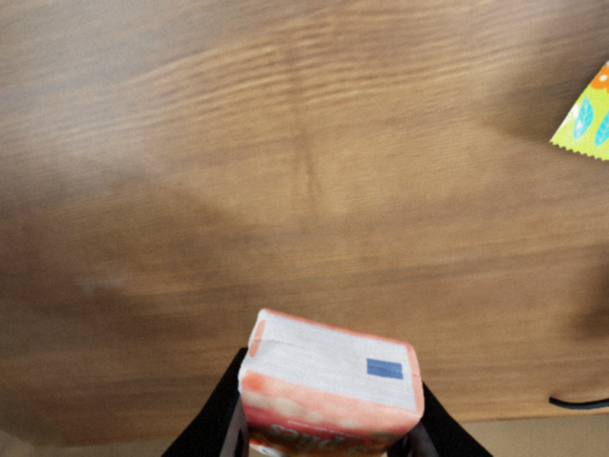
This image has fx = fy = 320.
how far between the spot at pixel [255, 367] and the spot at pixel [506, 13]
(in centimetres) The actual distance between the spot at pixel [255, 367] and the spot at pixel [506, 13] is close to 15.8 centimetres.
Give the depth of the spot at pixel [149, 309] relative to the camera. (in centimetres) The range from the camera to the spot at pixel [149, 309] is 25.0 centimetres.
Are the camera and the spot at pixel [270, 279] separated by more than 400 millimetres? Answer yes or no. No.
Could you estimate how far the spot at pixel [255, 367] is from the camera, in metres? From the lens, the spot at pixel [255, 367] is about 0.085 metres away.
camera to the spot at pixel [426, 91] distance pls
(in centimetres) Along the camera's viewing axis, the spot at pixel [426, 91] is 14.4 centimetres out.
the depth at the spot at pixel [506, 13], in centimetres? The spot at pixel [506, 13] appears at a camera distance of 12.5 centimetres.
